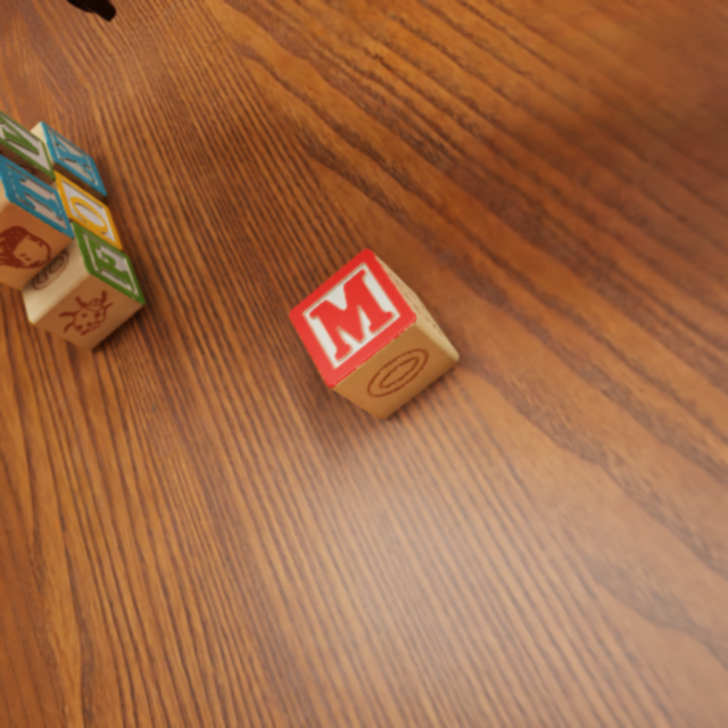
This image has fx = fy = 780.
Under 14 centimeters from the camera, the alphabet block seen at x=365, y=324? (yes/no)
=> no
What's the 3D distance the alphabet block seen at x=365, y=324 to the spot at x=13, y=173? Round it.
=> about 15 centimeters
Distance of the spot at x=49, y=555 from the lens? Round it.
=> about 28 centimeters
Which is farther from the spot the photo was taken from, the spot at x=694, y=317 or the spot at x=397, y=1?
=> the spot at x=397, y=1
